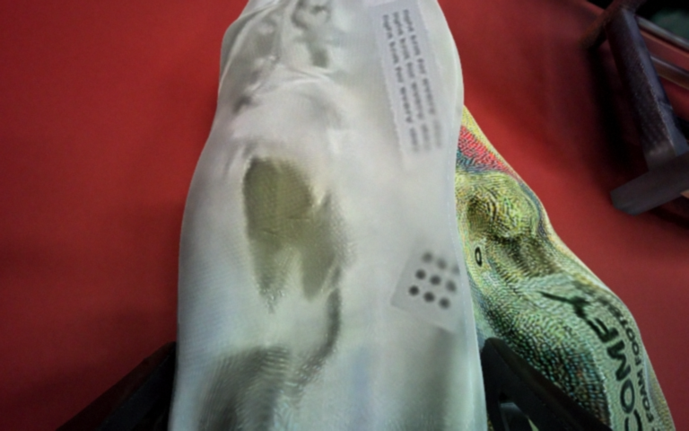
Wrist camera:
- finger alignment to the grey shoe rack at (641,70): 9.1 inches right, 2.4 inches up
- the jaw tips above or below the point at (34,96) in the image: below
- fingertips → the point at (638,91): 11.5 inches
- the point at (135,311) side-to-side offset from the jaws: 2.9 inches left
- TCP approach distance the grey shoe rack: 7.5 inches
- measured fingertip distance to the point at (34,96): 6.9 inches
